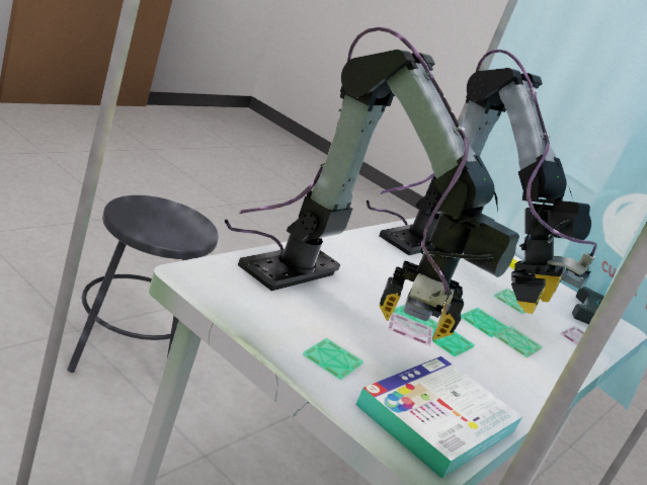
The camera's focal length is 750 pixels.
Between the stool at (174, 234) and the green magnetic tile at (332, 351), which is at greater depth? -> The stool.
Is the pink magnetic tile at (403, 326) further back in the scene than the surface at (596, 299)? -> No.
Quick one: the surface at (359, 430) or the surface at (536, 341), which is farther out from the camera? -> The surface at (536, 341).
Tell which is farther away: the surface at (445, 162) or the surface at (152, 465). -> The surface at (152, 465).
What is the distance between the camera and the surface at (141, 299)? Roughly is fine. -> 2.5 m.
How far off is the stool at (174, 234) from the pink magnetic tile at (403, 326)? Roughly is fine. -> 1.0 m.
